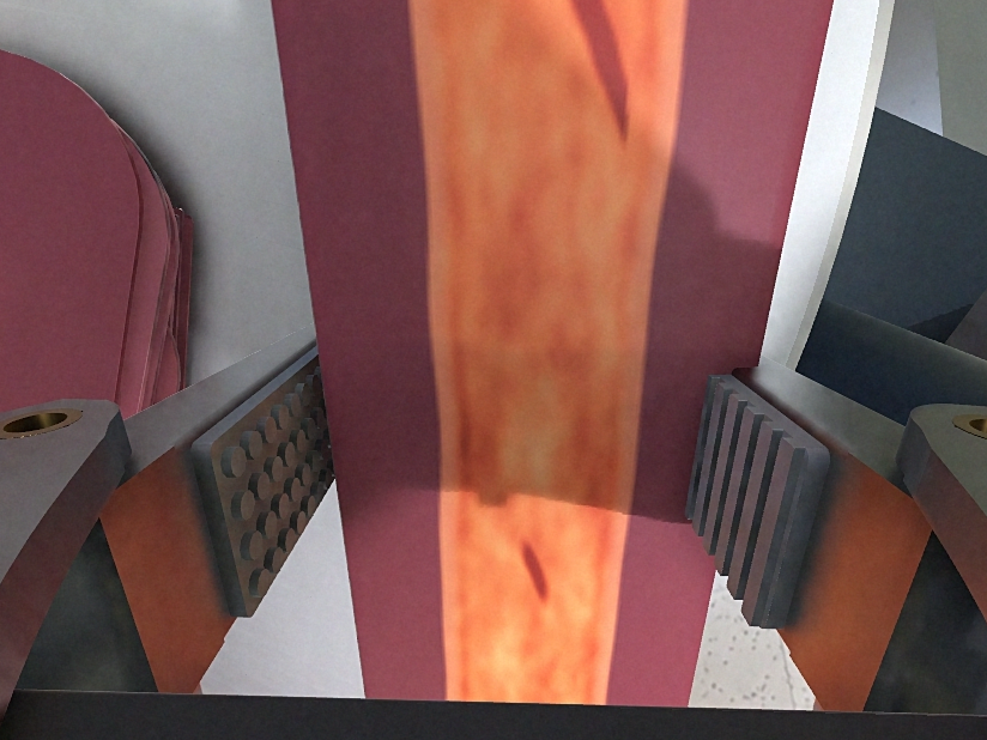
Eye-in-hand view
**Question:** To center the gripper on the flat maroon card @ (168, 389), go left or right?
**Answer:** Left

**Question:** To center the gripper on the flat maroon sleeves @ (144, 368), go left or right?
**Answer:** Left

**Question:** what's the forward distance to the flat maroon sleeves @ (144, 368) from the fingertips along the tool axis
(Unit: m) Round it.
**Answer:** 0.03 m

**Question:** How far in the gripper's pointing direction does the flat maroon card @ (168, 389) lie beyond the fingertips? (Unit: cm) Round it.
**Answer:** 4 cm

